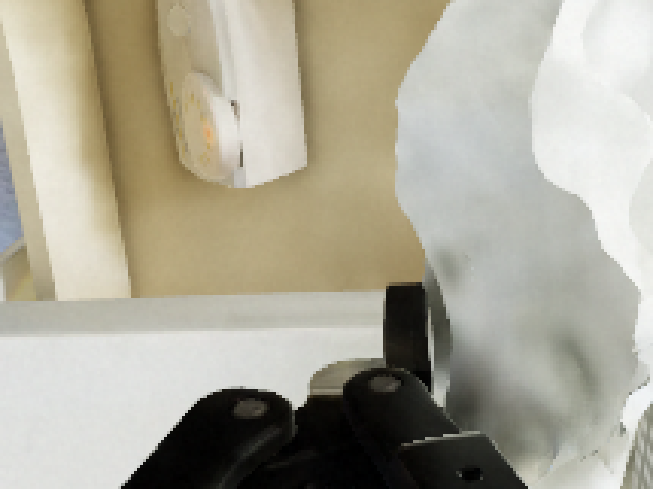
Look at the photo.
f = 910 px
What's the distance from my viewpoint to point (x=92, y=47)? In millimetres, please. Answer: 526 millimeters.
Who is nearer to the camera, point (x=344, y=95) or the white paper towel at (x=505, y=107)? Answer: The white paper towel at (x=505, y=107).
Work out which of point (x=311, y=147) and point (x=44, y=47) is closer to the camera. Answer: Point (x=44, y=47).
Guess how far point (x=347, y=104) is from the lens. In millimetres, please. Answer: 524 millimeters.
If I drew a straight line from point (x=16, y=138) to the white paper towel at (x=505, y=107), how long would it be? In millimetres, please. Answer: 373 millimeters.
Which is closest to the camera between point (x=16, y=138) and point (x=514, y=454)? Answer: Point (x=514, y=454).
how far point (x=311, y=147) from point (x=344, y=95)
In millimetres, please. Answer: 36 millimeters.
If you stretched a string from point (x=347, y=104) straight to point (x=92, y=47), how long would it be? In millimetres, please. Answer: 145 millimeters.
